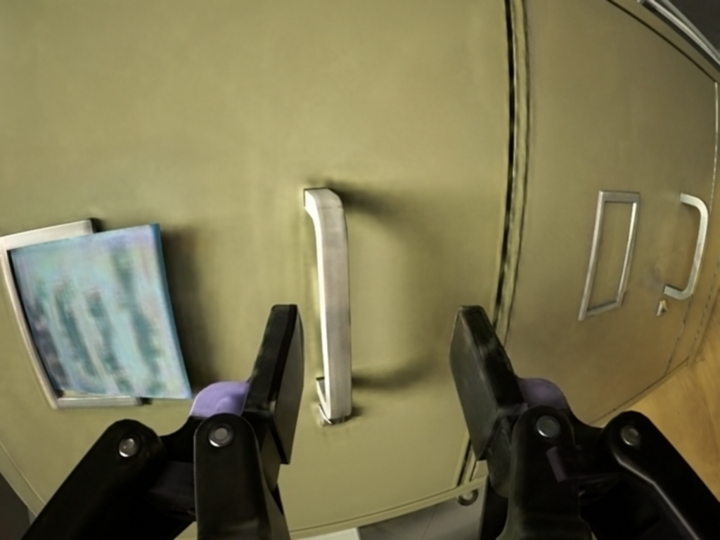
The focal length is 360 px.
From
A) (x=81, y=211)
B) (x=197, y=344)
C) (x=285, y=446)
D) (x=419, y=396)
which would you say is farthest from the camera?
(x=419, y=396)

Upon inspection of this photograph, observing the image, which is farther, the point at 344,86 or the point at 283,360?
the point at 344,86

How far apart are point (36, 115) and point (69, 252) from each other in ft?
0.190

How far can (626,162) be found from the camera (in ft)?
0.604

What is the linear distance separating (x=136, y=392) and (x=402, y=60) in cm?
18.1

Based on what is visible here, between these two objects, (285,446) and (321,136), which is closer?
(285,446)

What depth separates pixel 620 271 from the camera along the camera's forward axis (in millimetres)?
213

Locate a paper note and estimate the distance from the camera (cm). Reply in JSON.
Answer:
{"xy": [121, 334], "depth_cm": 12.1}

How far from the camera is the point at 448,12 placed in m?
0.124

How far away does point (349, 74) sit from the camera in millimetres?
123

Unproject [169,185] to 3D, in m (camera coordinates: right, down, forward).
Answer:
(-0.070, -0.031, 0.117)

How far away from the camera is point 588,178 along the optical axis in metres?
0.177

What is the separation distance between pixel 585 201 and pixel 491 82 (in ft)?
0.315

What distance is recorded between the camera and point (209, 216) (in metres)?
0.125

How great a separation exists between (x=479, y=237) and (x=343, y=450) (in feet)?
0.443

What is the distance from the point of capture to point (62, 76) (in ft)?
0.290

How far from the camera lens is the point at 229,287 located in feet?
0.446

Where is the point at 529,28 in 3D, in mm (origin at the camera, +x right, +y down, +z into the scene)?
(86, -122, 138)
